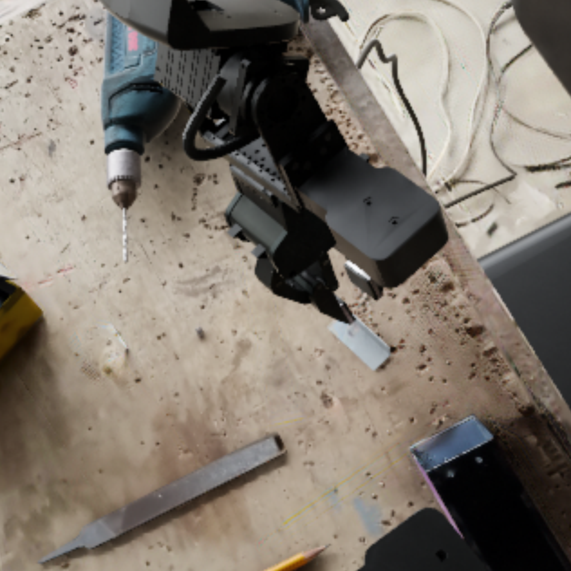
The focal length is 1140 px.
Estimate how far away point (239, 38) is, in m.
0.586
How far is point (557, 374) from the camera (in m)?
1.308
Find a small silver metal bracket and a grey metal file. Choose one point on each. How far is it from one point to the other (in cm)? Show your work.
Small silver metal bracket: at (367, 347), depth ≈ 81.8 cm
Grey metal file: at (96, 532), depth ≈ 80.3 cm
Offset in the image plane ≈ 23.2 cm
Depth offset = 81.8 - 80.3 = 1.5 cm
Distance = sqrt(offset in the image plane^2 + depth offset^2) = sqrt(23.2^2 + 1.5^2) = 23.2 cm
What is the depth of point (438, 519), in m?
0.574
